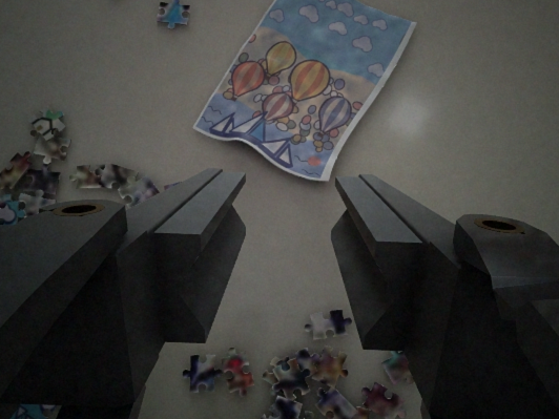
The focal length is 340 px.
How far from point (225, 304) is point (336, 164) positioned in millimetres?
111

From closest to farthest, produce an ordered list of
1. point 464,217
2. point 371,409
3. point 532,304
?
point 532,304 → point 464,217 → point 371,409

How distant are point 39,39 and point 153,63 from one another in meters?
0.08

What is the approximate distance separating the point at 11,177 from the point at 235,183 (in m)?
0.20

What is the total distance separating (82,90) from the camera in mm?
228

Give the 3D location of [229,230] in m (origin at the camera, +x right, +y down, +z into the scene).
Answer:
(-0.014, 0.006, 0.097)

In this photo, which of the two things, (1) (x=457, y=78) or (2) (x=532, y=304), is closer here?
(2) (x=532, y=304)

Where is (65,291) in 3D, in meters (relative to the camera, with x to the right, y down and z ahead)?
(-0.019, 0.007, 0.031)

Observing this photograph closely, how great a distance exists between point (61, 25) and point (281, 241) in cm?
20.6

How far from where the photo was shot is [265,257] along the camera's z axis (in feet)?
0.68

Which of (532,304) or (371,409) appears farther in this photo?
(371,409)

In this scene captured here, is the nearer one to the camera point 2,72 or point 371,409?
point 371,409

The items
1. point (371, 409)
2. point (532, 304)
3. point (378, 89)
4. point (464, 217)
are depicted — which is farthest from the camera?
point (378, 89)

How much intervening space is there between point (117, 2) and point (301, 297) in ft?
0.76

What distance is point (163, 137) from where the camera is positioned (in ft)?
0.73

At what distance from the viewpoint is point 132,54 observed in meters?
0.23

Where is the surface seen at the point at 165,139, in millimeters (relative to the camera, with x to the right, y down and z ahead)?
(-73, -45, 222)

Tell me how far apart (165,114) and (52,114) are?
2.80 inches

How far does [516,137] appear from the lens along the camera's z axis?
216mm

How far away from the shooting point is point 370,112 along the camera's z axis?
22.1cm

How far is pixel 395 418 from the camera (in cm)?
19.2

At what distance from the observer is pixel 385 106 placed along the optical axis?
0.22 meters

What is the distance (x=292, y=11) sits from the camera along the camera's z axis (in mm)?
232
